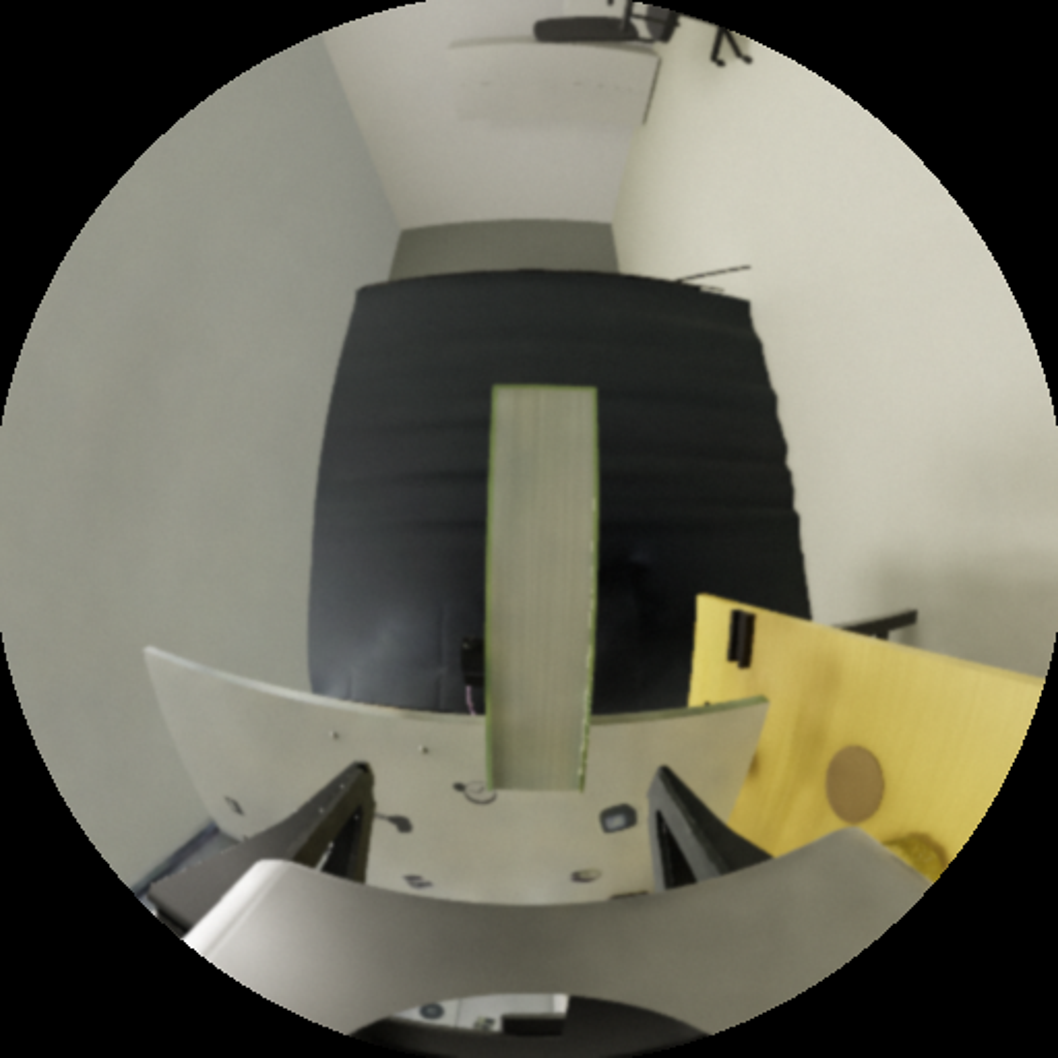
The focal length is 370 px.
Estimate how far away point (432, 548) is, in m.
1.301
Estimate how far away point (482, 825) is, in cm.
30.0
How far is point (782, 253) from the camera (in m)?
1.059
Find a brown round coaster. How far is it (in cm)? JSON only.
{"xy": [844, 782], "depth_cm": 24.9}
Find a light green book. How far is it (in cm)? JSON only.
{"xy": [565, 494], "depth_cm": 13.8}
